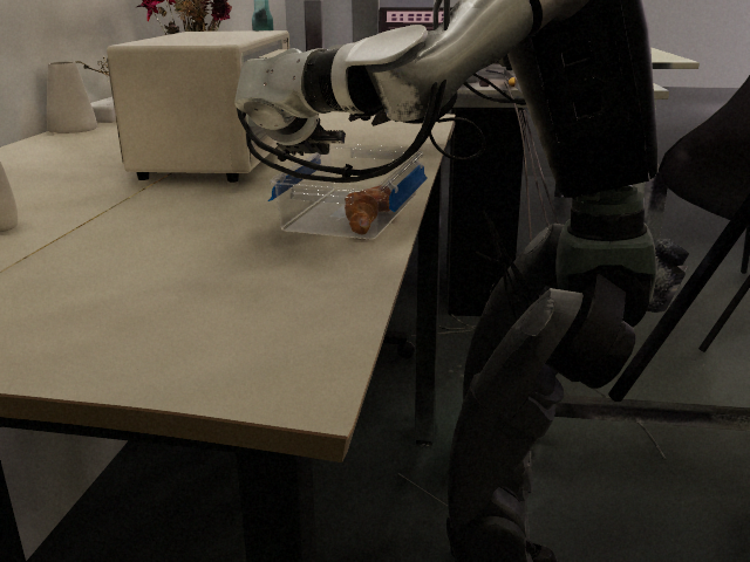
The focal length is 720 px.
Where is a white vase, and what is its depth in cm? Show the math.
Pixel: (63, 109)
Endpoints: (72, 62), (72, 133)
Size in the image = 133 - 62 = 71 px
Real size ≈ 13.0 cm
Distance = focal length · real size / size in the image = 720 · 13.0 / 71 = 131.8 cm
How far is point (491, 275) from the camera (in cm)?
234.6
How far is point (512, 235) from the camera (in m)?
2.287
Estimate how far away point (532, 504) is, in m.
1.546
